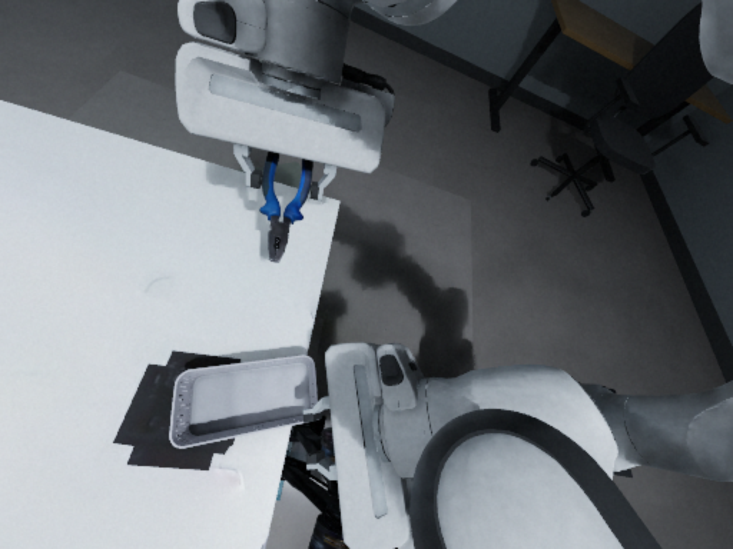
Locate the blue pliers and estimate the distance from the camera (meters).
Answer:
(278, 229), 0.287 meters

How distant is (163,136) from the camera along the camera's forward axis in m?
1.340

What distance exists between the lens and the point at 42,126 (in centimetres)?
44.9

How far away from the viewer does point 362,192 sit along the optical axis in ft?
5.175

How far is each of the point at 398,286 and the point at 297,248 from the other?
3.129 feet

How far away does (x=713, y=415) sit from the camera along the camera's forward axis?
1.172ft

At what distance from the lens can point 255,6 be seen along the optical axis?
0.195 m

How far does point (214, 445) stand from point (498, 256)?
1.754m

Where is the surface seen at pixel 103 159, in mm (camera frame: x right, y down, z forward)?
(-462, -203, 458)

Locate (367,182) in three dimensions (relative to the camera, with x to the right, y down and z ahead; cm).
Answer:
(0.4, -57.5, 161.9)

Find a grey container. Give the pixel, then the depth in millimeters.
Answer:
(272, 396), 390 millimeters

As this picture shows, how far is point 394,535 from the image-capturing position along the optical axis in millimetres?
243

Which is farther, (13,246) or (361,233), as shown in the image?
(361,233)

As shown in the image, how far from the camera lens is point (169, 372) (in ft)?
1.206

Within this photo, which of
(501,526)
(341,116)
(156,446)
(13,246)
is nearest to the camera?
(501,526)

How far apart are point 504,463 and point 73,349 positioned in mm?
510

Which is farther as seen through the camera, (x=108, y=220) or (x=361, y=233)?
(x=361, y=233)

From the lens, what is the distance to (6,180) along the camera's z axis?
0.402m

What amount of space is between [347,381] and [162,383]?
26.8cm
